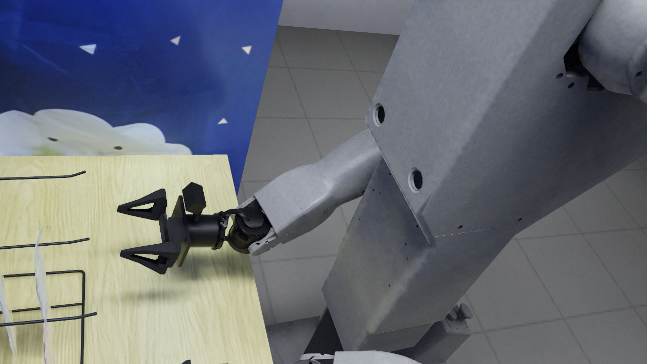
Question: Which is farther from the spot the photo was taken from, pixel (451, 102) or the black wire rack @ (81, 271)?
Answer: the black wire rack @ (81, 271)

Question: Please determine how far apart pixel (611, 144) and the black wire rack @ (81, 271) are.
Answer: 35.3 in

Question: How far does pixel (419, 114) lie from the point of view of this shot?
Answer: 25.6 in

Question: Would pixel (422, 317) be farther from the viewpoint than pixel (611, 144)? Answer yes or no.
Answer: yes

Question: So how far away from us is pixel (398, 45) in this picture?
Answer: 27.0 in

